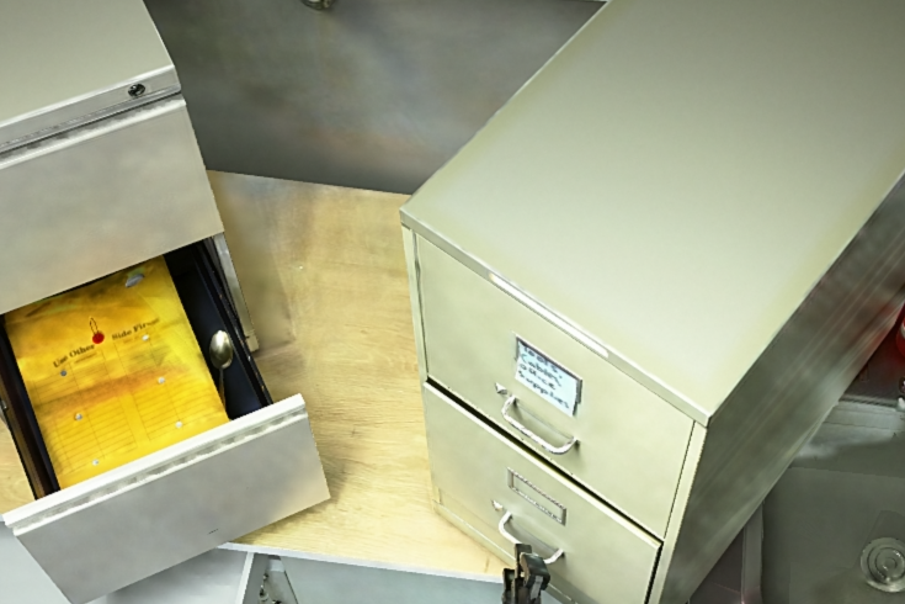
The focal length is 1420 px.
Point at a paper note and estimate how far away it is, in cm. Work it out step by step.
Location: (560, 387)
Endpoints: (517, 359), (574, 399)
Apparent size = √((574 - 517)² + (399 - 359)²) = 70 px
Physical size ≈ 7.6 cm
Depth = focal length × physical size / apparent size = 1420 × 7.6 / 70 = 154.2 cm
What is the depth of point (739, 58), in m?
1.546
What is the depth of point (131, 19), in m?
1.637
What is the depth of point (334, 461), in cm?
213.5
